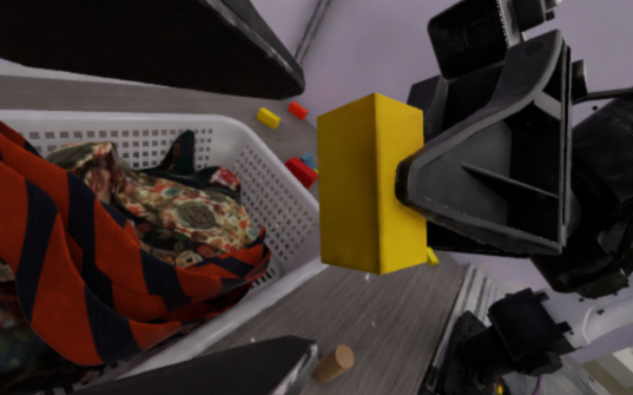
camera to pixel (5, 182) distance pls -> 15.9 centimeters
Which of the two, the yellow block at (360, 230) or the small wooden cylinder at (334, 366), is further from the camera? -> the small wooden cylinder
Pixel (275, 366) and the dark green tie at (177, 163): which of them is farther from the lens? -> the dark green tie at (177, 163)
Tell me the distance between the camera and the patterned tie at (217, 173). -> 38.5 centimeters
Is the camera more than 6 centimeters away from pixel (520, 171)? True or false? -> true
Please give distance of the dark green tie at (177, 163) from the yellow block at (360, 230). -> 35.6 centimeters
